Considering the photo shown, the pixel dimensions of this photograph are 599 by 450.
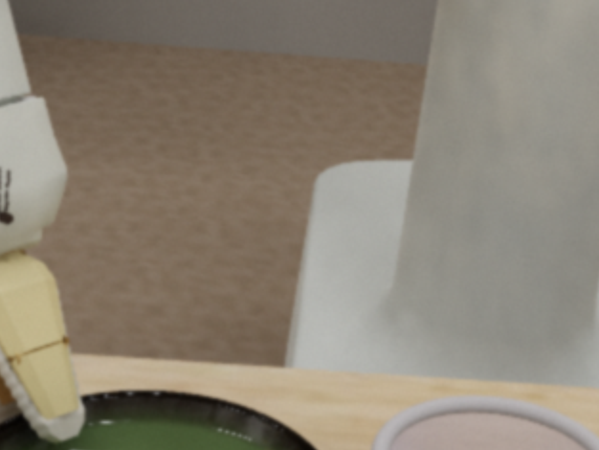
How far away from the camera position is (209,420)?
2.578 ft

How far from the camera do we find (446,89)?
3.746ft

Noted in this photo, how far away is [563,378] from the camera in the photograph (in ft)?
3.997

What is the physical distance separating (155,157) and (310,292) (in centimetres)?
109.8

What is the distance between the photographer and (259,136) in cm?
251.5

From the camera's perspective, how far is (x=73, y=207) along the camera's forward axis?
7.220 feet

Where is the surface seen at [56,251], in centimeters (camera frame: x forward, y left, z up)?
(205.7, 34.8, -3.9)

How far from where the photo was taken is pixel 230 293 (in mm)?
1963

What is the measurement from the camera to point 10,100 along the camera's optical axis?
0.739 meters

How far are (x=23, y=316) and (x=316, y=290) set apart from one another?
638mm

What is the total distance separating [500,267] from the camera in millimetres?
1164

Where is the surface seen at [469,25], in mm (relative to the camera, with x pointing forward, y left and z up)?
(1104, -129, 150)

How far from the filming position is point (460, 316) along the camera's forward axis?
1192mm

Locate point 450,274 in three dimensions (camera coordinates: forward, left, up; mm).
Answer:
(1185, -125, -41)

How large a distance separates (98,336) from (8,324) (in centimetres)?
111.5
